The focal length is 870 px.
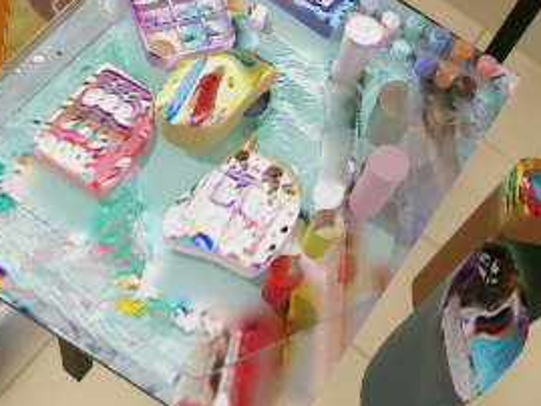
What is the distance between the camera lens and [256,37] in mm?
1344

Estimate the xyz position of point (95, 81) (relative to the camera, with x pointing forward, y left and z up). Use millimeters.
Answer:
(1233, 250, 173)

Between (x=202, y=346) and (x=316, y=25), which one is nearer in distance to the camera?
(x=202, y=346)

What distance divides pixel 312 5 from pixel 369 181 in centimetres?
34.3

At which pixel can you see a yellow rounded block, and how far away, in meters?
(200,107), 1.186 meters

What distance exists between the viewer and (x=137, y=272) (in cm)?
116.4

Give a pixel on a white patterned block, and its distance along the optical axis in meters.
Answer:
(246, 240), 1.166 meters

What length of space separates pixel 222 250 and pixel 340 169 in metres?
0.23

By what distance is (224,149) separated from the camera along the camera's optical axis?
4.123 feet

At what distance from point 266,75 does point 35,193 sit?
0.36 m

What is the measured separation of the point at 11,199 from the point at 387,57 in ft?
2.00

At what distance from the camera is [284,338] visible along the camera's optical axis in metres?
1.16

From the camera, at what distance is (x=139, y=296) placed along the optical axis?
1152mm

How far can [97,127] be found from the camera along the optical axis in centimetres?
119.7

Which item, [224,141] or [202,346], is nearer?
[202,346]

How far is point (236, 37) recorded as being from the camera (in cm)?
133.9

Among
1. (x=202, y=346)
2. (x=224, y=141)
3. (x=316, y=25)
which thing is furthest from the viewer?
(x=316, y=25)

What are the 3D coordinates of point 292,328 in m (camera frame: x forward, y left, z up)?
(1.167, -0.029, -0.163)

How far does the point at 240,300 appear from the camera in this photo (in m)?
1.17
